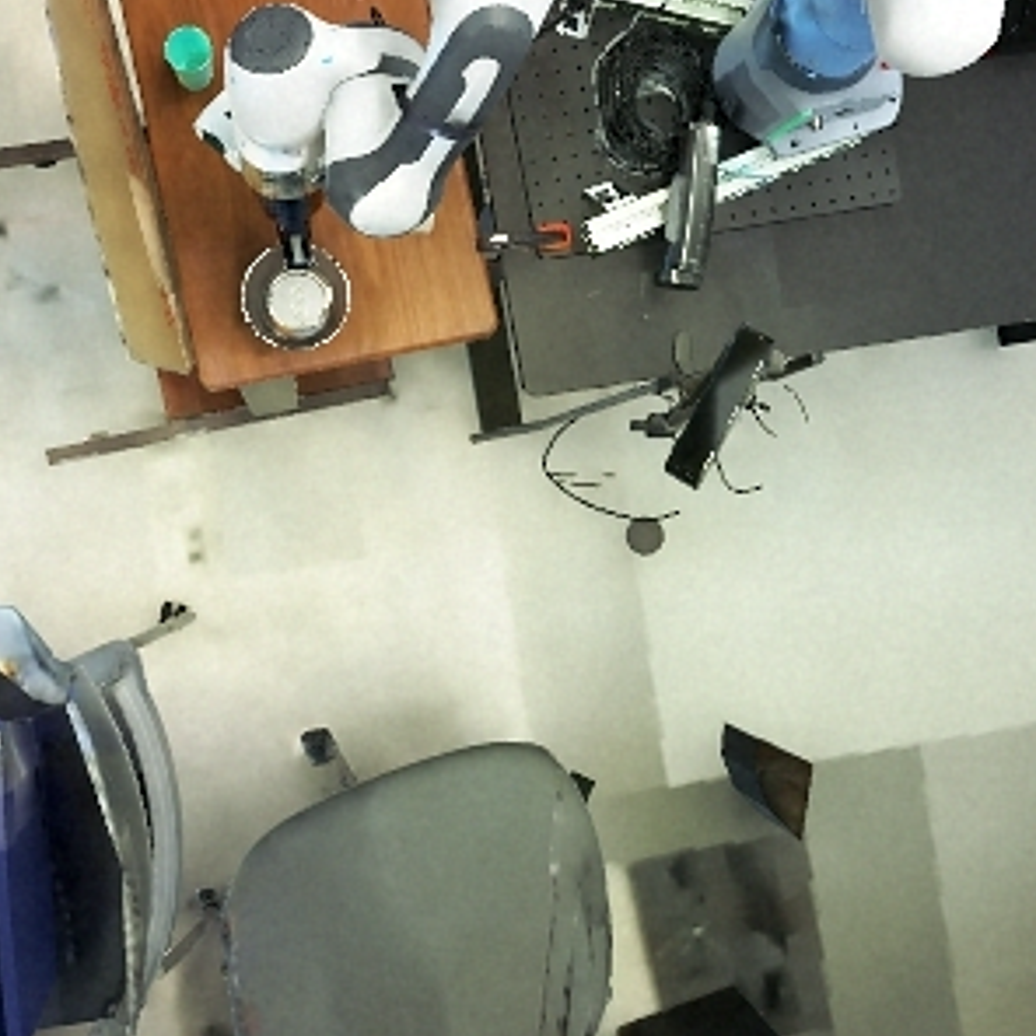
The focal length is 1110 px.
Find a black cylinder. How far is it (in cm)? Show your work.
Location: (687, 183)
Edge pixels: (677, 290), (707, 70)
Apparent size = sqrt((707 - 677)^2 + (290 - 70)^2) = 222 px
True size ≈ 26.4 cm
Distance = focal length * true size / apparent size = 1110 * 26.4 / 222 = 132.0 cm
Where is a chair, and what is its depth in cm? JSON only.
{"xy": [113, 929], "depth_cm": 153.2}
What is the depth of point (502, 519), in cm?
210.5
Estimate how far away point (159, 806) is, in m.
1.52
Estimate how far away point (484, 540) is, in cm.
210.0
